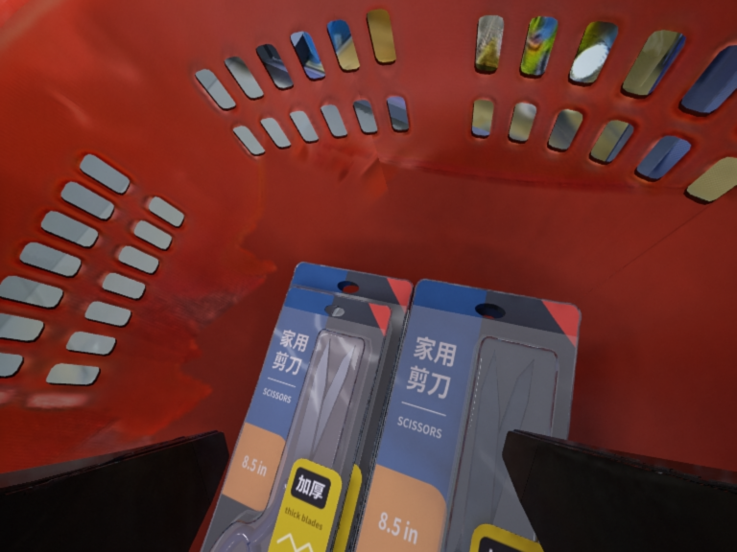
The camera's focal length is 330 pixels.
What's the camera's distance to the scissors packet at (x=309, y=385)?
Maybe 205 mm.
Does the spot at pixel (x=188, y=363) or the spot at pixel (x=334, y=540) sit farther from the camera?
The spot at pixel (x=188, y=363) is the farther one.
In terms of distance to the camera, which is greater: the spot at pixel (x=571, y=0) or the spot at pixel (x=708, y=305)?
I'd go with the spot at pixel (x=708, y=305).
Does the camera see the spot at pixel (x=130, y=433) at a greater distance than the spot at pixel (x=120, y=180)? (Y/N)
N
